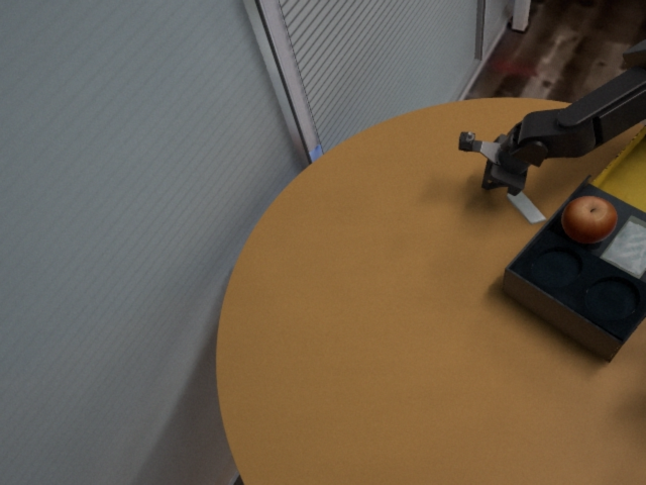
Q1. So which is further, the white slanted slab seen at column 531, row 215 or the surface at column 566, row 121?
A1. the white slanted slab seen at column 531, row 215

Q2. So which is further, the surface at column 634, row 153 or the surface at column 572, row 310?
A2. the surface at column 634, row 153

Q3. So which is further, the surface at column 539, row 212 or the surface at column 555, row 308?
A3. the surface at column 539, row 212

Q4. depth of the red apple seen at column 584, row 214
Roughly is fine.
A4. 89 centimeters

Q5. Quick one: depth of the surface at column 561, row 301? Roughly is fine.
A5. 88 centimeters

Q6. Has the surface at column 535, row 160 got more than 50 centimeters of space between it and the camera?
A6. yes

